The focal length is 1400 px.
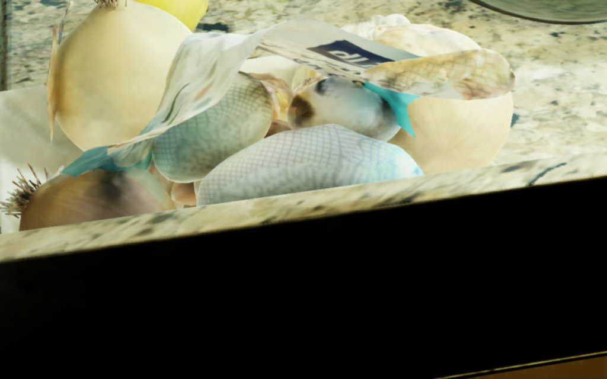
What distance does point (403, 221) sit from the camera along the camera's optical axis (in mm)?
610

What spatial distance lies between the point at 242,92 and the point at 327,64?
0.04m

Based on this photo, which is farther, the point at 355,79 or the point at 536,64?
the point at 536,64

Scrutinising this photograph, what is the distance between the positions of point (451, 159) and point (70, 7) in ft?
0.75

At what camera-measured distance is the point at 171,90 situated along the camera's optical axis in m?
0.66

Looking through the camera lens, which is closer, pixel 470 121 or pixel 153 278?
pixel 153 278

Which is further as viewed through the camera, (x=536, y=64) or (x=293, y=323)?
(x=536, y=64)

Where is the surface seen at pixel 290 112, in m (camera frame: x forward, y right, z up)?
(0.688, -0.007, 0.038)

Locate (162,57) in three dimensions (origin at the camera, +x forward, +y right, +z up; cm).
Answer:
(78.3, -7.9, 7.4)

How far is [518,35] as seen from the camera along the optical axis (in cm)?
96.8

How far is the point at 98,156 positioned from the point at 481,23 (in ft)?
1.46

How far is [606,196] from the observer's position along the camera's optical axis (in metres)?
0.62

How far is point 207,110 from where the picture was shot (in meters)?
0.66

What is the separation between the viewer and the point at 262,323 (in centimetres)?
62.4

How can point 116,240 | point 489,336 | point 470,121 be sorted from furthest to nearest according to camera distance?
point 470,121
point 489,336
point 116,240

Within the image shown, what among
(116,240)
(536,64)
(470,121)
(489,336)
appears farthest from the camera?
(536,64)

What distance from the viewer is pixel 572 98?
88.7cm

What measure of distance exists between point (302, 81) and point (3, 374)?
0.31m

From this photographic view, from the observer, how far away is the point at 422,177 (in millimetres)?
623

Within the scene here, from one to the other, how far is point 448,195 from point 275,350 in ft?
0.35

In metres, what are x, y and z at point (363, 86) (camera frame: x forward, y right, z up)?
(0.688, 0.030, 0.051)

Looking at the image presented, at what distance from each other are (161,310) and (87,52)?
0.722 feet

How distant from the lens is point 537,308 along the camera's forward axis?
2.132ft
